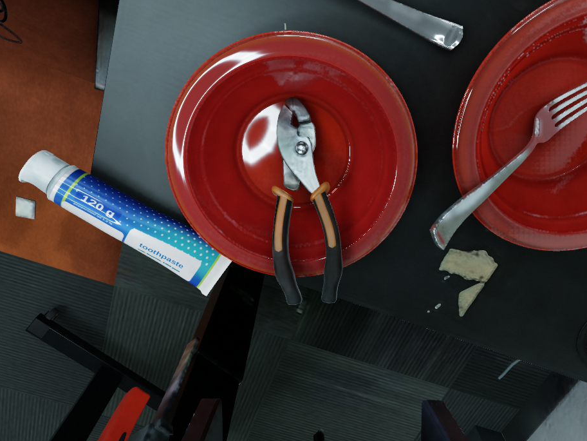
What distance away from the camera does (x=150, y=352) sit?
138.4cm

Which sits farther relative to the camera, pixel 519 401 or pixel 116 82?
pixel 519 401

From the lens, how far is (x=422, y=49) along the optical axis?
11.03 inches

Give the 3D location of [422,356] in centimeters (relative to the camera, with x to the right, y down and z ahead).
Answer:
(44.9, 47.2, 132.7)

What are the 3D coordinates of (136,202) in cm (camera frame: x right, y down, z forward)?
(-13.1, -1.5, 32.5)

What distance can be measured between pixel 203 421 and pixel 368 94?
20.8 centimetres

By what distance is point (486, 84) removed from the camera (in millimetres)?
240

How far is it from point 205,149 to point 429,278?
0.23 metres

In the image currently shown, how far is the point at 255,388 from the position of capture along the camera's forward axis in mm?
1427

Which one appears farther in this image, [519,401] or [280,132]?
[519,401]

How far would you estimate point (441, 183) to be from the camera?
0.32 metres

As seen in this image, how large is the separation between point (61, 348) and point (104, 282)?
0.825 feet

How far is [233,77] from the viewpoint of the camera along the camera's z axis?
25.2 centimetres

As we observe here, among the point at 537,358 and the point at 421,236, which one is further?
the point at 537,358

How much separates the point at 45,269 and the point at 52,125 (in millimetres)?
481

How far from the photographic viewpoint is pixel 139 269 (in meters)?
1.25

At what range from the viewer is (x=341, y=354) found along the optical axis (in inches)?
52.84
